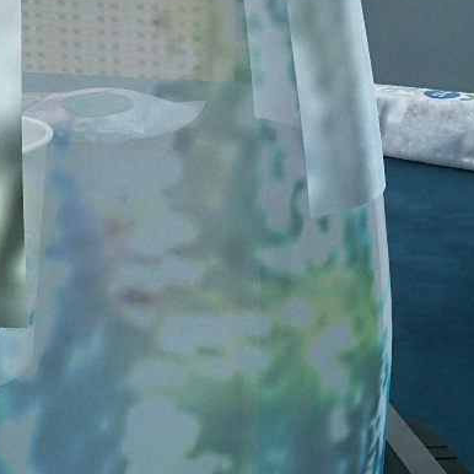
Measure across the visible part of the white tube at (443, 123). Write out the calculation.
True size ≈ 5.3 cm
Opposite edges: (439, 164), (448, 90)
Size in pixels = √((448 − 439)² + (164 − 90)²) = 75 px
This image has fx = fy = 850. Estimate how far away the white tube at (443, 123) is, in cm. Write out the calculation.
Distance = focal length × true size / size in pixels = 850 × 5.3 / 75 = 60.1 cm
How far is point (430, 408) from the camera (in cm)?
28.4
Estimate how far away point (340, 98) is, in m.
0.098
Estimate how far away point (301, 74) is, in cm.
9.5
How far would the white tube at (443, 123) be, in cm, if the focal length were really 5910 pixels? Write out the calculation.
Distance = focal length × true size / size in pixels = 5910 × 5.3 / 75 = 417.6 cm
